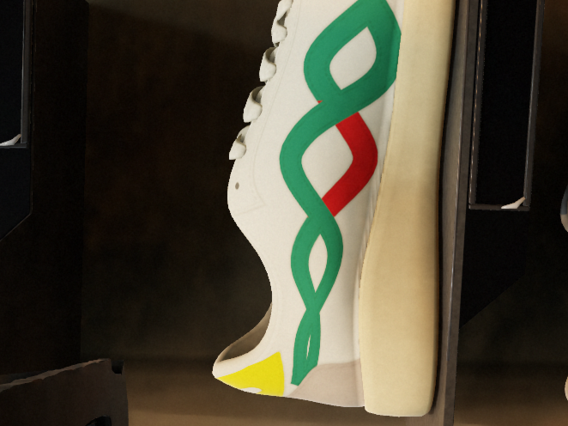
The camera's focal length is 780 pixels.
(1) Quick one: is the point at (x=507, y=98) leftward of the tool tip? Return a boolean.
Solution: false
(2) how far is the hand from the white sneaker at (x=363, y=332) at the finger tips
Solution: 6.2in
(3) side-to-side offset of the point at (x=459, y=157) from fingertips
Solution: right 1.5in
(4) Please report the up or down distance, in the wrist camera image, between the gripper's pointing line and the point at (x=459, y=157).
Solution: up 0.6in
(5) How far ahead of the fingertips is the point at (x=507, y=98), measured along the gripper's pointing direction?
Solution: 5.9in
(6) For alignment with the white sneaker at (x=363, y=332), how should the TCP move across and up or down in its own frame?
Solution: right 0.2in, then down 2.1in
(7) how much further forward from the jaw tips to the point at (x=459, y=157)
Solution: 5.8in
